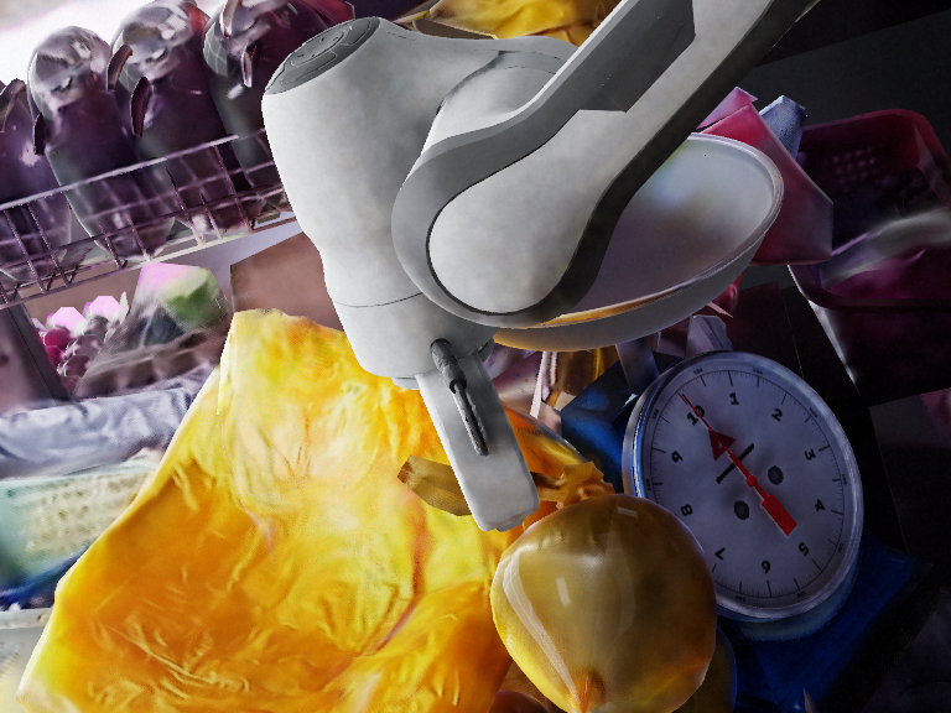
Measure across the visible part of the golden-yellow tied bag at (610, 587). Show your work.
Real span: about 13.0 cm
Endpoints: (491, 587), (715, 587)
Span in the image = 715 - 491 = 224 px
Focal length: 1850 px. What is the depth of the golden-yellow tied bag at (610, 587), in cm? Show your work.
Depth = focal length * real span / span in the image = 1850 * 13.0 / 224 = 107.4 cm
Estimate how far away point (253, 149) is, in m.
1.601
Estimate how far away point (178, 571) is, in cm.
137.3
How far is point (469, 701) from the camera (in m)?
1.202
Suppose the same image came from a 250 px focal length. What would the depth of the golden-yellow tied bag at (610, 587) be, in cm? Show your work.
Depth = focal length * real span / span in the image = 250 * 13.0 / 224 = 14.5 cm
